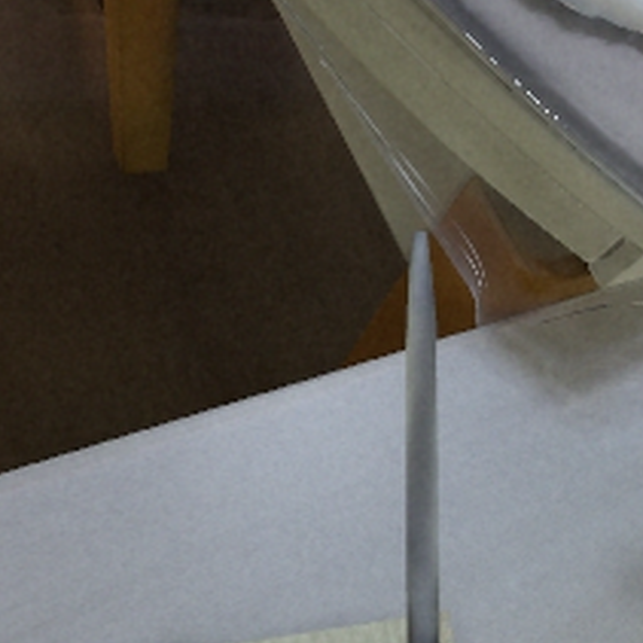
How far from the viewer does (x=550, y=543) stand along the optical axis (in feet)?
0.838

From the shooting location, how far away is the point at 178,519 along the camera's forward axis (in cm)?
22.5

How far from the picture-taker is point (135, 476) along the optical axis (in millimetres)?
230

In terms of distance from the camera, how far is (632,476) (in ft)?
0.945

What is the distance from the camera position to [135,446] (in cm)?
23.6

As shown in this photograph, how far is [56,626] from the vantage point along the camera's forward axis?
197 millimetres

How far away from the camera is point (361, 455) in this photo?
257 mm

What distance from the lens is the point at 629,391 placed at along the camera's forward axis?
319 mm

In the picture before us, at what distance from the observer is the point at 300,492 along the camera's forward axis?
0.791 feet
